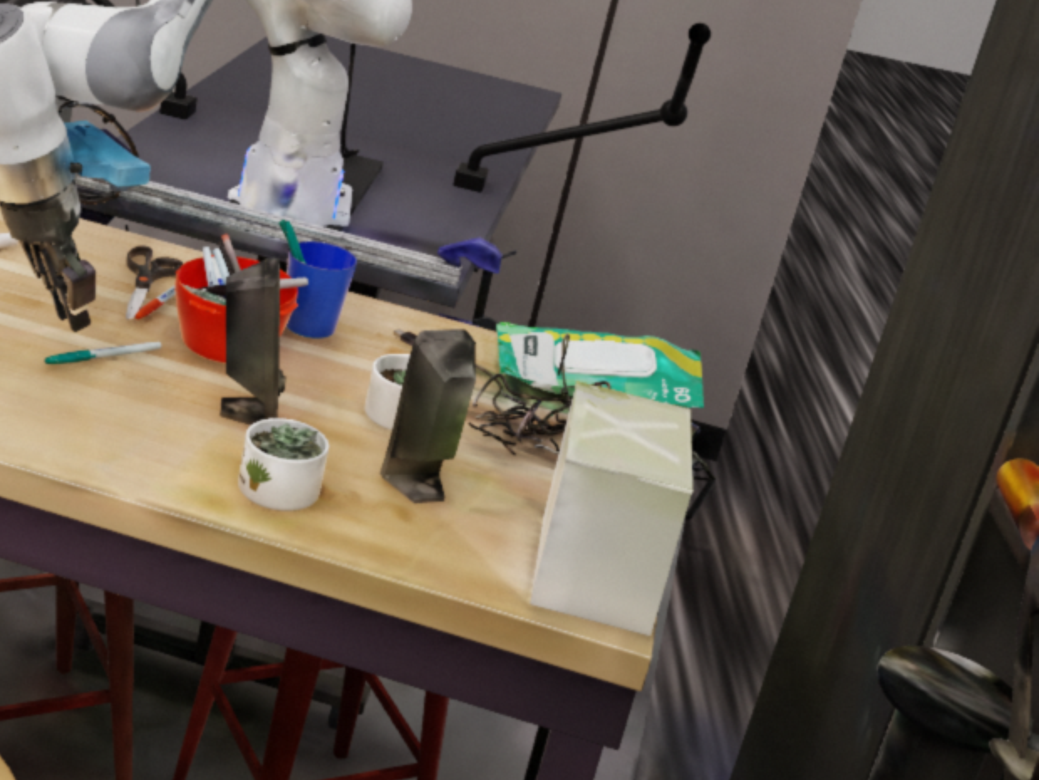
Which has the bigger maximum extent, the black speaker near (436, 413) or the white box near (617, 569)?
The white box.

Before I do anything, I need to know how wide the black speaker near (436, 413) is.
Around 7 cm.

